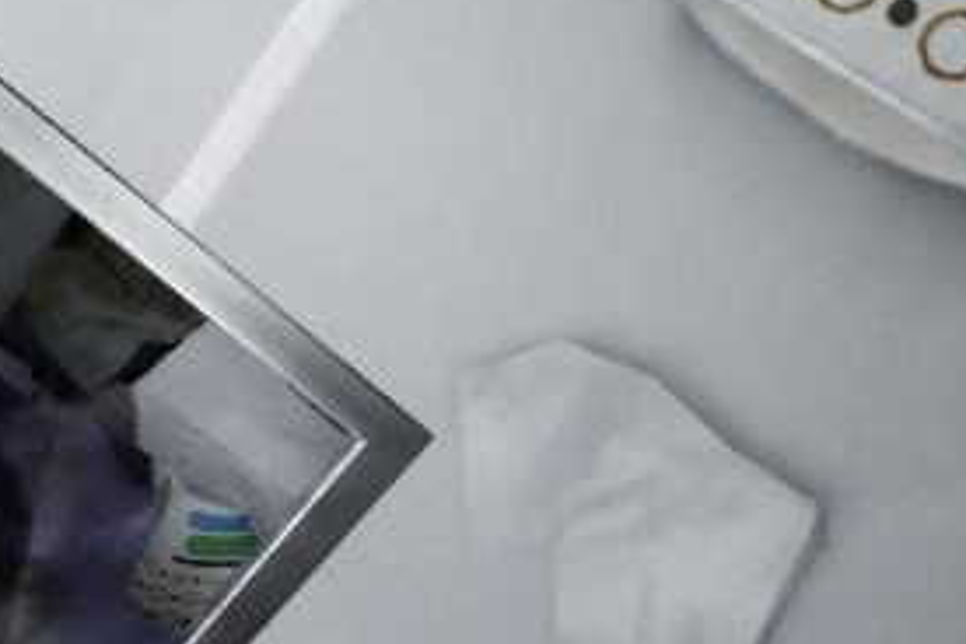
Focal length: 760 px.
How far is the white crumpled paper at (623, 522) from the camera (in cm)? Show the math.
Real size ≈ 12.8 cm
Opposite edges: (458, 395), (771, 636)
Size in the image = √((771 − 458)² + (636 − 395)²) = 395 px
Distance from the camera = focal length × real size ÷ size in the image = 760 × 12.8 ÷ 395 = 24.6 cm
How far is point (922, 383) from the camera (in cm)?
23.1
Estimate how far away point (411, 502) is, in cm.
25.8
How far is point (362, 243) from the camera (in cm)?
23.5
